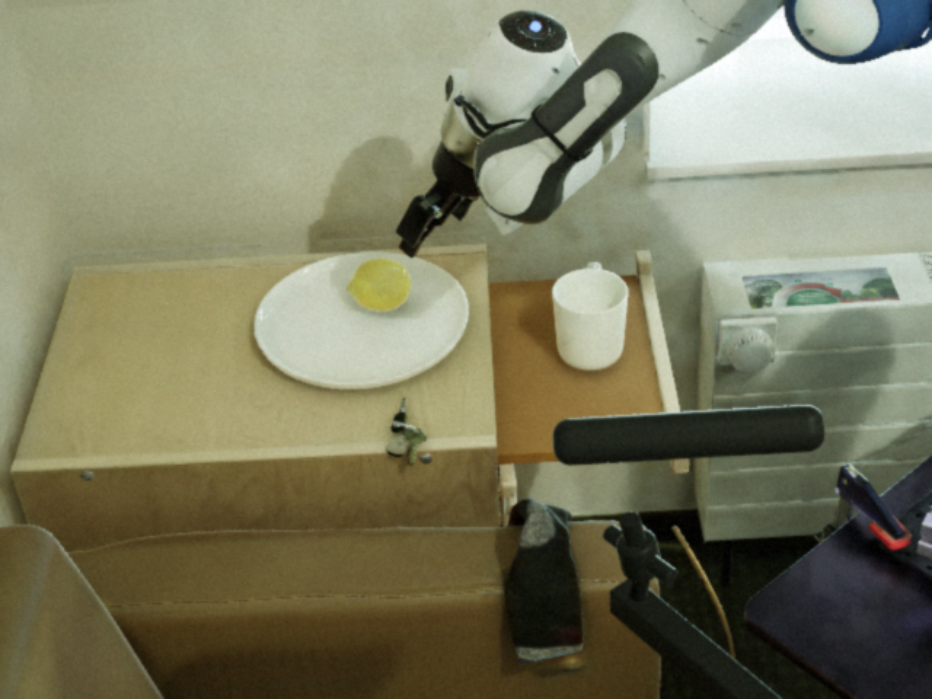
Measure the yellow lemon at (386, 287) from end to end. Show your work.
True size ≈ 7.2 cm
Edges: (355, 272), (407, 298)
Size in pixels = √((407 - 355)² + (298 - 272)²) = 58 px
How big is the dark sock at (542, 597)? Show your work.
True size ≈ 17.3 cm
Edges: (533, 499), (548, 657)
Size in pixels = √((548 - 533)² + (657 - 499)²) = 159 px
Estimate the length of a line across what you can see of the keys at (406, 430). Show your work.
True size ≈ 4.3 cm
Edges: (391, 424), (426, 439)
Size in pixels = √((426 - 391)² + (439 - 424)²) = 38 px
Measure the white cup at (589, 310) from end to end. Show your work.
True size ≈ 13.3 cm
Edges: (589, 263), (589, 369)
Size in pixels = 369 - 263 = 106 px
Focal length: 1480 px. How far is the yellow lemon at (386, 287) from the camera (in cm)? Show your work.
Depth = focal length · true size / size in pixels = 1480 · 7.2 / 58 = 183.7 cm
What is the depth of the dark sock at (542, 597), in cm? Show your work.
Depth = focal length · true size / size in pixels = 1480 · 17.3 / 159 = 161.0 cm
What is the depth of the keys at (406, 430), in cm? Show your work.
Depth = focal length · true size / size in pixels = 1480 · 4.3 / 38 = 167.5 cm
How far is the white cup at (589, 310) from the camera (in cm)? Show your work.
Depth = focal length · true size / size in pixels = 1480 · 13.3 / 106 = 185.7 cm
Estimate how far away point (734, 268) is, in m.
2.10
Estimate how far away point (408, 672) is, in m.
1.62
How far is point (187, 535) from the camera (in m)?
1.61
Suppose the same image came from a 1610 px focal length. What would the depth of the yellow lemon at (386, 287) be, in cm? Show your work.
Depth = focal length · true size / size in pixels = 1610 · 7.2 / 58 = 199.9 cm
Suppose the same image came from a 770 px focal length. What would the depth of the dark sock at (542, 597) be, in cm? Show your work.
Depth = focal length · true size / size in pixels = 770 · 17.3 / 159 = 83.8 cm
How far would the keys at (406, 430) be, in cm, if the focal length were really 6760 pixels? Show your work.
Depth = focal length · true size / size in pixels = 6760 · 4.3 / 38 = 764.9 cm
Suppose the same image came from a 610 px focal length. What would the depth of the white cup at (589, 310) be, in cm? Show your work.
Depth = focal length · true size / size in pixels = 610 · 13.3 / 106 = 76.5 cm
